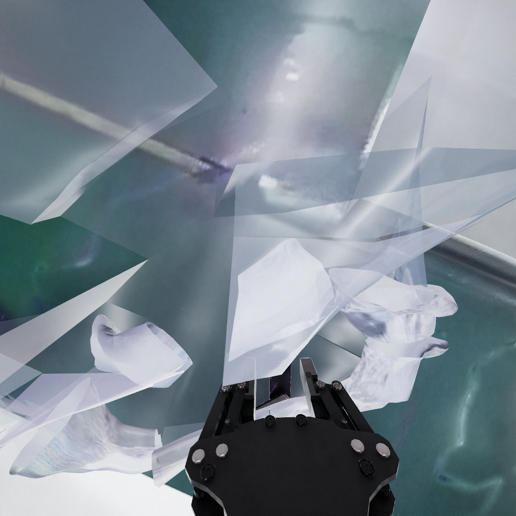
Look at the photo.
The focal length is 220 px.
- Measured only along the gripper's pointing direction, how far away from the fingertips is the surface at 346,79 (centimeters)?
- ~8.7 cm
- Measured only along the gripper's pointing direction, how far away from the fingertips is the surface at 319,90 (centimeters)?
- ~8.5 cm
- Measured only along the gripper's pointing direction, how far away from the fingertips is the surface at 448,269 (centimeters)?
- ~3.9 cm
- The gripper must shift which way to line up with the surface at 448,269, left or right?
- right
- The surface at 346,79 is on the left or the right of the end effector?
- right
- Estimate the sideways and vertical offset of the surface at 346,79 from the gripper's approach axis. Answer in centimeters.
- right: 6.6 cm, up: 23.5 cm
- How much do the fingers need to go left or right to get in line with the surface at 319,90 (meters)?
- right: 0.041 m
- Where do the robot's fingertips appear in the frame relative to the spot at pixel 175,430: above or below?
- above
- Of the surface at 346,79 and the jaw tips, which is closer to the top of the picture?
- the surface at 346,79
